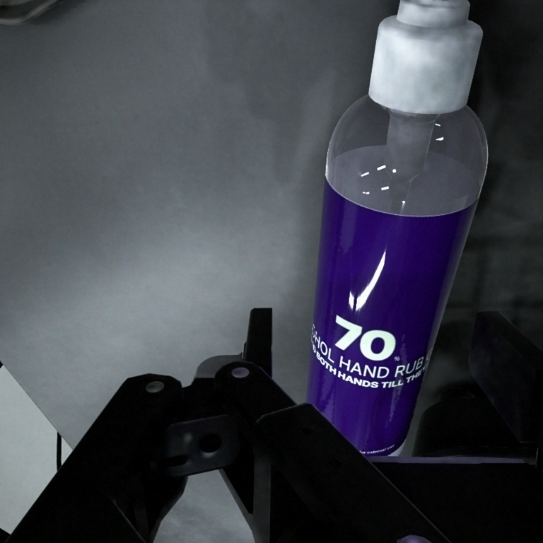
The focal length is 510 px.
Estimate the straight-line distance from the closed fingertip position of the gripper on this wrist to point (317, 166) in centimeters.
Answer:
6.3

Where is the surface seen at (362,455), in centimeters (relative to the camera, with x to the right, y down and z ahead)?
(1.5, 3.0, 8.3)

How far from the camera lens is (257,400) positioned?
104 mm

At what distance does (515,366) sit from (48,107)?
0.183 m

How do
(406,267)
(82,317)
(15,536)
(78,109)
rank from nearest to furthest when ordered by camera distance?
(15,536)
(406,267)
(78,109)
(82,317)

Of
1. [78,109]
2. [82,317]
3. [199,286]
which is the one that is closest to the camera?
[78,109]

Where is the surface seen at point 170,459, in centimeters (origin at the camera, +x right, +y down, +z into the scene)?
(-2.2, 4.1, 11.0)

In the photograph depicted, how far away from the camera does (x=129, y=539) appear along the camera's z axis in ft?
0.236

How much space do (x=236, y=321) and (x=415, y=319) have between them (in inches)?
4.01

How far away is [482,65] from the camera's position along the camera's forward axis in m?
0.157

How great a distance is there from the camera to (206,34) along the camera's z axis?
16.6 centimetres

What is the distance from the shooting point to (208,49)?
0.169 meters

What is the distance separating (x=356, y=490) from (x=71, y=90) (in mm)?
173

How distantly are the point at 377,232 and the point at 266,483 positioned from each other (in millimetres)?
79

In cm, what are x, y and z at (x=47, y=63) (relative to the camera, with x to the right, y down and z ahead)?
(-8.1, -7.5, 18.2)

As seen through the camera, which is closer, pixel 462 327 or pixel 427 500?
pixel 427 500

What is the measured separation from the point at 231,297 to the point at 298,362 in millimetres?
50

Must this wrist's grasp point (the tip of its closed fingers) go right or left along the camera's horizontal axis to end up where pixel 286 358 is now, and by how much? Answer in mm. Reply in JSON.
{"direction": "left", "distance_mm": 24}

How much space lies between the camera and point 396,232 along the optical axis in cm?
14.4

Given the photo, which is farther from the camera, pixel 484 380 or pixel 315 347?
pixel 315 347

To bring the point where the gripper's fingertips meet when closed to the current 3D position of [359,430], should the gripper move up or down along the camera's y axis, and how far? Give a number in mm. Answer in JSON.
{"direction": "down", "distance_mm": 45}

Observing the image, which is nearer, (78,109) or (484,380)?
(484,380)

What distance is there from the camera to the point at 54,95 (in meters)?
0.190

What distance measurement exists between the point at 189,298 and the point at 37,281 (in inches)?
3.12

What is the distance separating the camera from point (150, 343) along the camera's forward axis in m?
0.266

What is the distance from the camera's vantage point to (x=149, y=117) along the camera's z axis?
0.617ft

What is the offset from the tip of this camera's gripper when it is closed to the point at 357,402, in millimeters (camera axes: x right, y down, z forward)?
(1, 31, 25)
